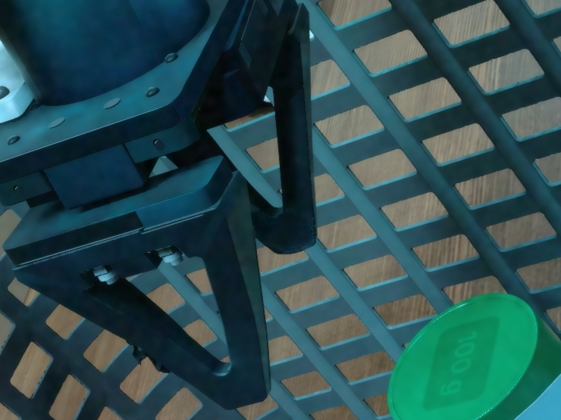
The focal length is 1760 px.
direct distance the surface at (371, 212)–the surface at (182, 139) (inches): 9.3
3D dist the surface at (287, 70) to the surface at (345, 117) (inches): 21.7
more distant of the surface at (345, 117) / the surface at (472, 3): surface at (345, 117)
